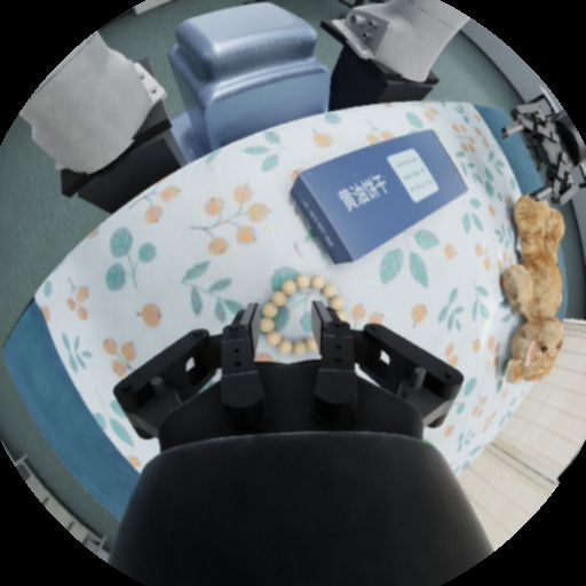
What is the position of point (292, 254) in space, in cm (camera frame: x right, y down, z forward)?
(-0.1, -3.8, 22.1)

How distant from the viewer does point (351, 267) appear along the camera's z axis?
0.230 meters

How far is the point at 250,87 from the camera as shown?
25.9 cm

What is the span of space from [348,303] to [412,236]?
11.8cm

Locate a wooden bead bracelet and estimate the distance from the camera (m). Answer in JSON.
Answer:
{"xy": [290, 286], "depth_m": 0.207}

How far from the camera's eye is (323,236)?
209 mm

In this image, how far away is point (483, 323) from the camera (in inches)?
10.52

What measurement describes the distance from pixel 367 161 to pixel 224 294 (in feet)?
0.619

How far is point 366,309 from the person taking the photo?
0.234 meters

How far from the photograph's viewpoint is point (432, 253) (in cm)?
24.6

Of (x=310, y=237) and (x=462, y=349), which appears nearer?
(x=310, y=237)

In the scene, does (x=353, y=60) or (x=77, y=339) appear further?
(x=353, y=60)

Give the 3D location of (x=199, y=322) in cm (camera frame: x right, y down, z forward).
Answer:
(-9.2, 2.9, 20.9)

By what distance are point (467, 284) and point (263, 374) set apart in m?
0.321

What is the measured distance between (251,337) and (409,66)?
1.528ft

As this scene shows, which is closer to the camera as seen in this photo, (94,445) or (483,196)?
(94,445)

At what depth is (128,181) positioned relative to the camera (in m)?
0.231

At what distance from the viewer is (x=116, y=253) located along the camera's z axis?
19.3 cm

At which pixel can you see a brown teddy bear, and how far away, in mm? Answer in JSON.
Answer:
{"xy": [537, 356], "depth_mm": 211}
